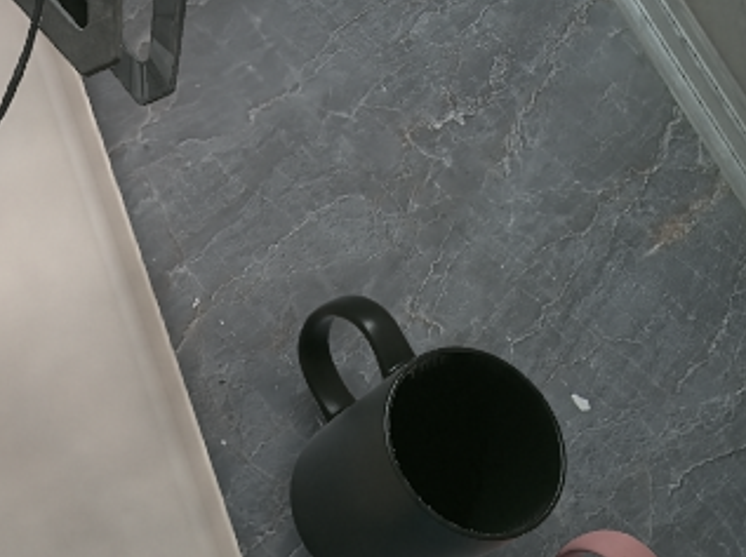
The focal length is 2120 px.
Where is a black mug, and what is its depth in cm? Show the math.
Location: (438, 426)
Edges: (308, 440), (567, 453)
Size in pixels = √((567 − 308)² + (453 − 440)²) = 259 px
Physical size ≈ 11.2 cm
Distance = focal length × physical size ÷ size in pixels = 2120 × 11.2 ÷ 259 = 91.7 cm
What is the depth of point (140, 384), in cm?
92.1
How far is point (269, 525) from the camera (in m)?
0.92
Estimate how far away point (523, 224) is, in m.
1.02
